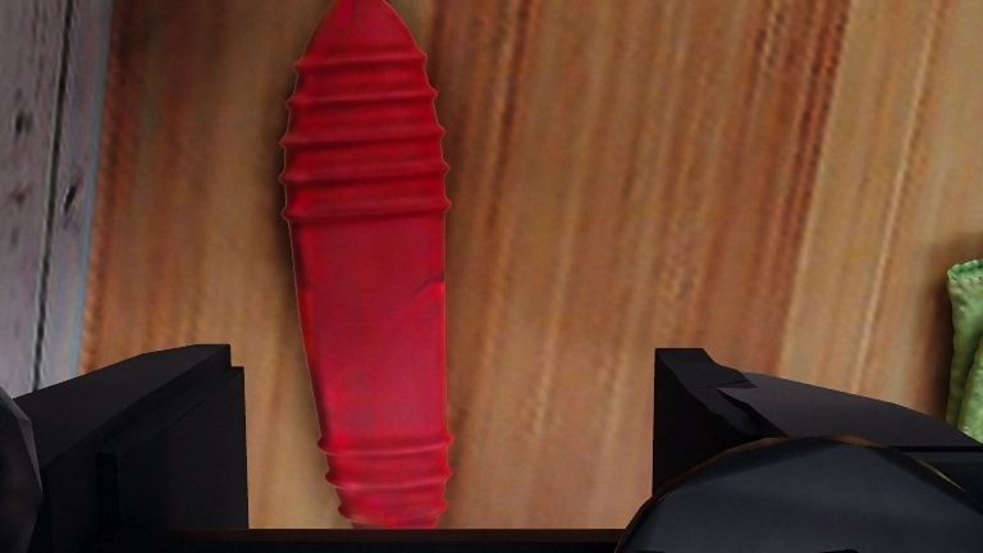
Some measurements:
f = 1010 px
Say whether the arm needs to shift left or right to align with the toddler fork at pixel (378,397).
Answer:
left
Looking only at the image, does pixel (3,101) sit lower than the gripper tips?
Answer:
no
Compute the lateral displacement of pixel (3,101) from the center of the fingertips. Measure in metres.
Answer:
0.057 left
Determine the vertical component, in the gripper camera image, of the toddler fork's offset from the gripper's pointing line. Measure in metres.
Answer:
0.001 up
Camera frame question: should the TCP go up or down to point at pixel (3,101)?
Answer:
up
